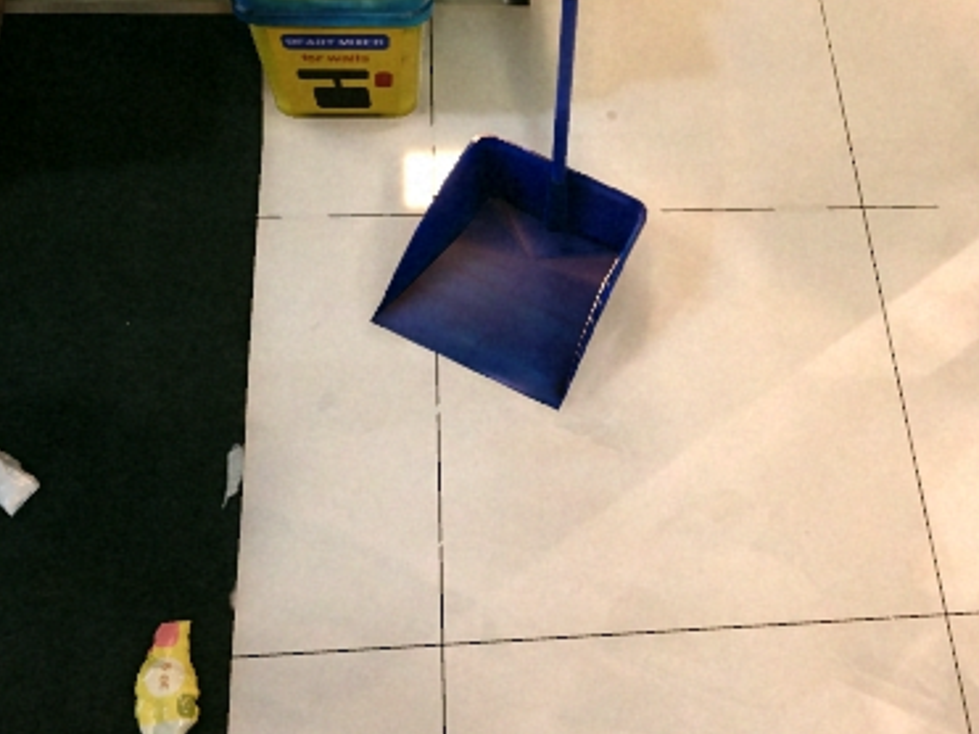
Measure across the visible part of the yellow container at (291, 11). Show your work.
Real size ≈ 21.6 cm
Edge pixels: (251, 34), (421, 34)
Apparent size = 421 - 251 = 170 px
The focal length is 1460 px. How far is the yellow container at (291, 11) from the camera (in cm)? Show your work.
Distance = focal length × real size / apparent size = 1460 × 21.6 / 170 = 185.5 cm
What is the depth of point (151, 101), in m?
2.015
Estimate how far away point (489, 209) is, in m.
1.985
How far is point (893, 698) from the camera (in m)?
1.694
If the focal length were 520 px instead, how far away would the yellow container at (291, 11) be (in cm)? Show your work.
Distance = focal length × real size / apparent size = 520 × 21.6 / 170 = 66.1 cm
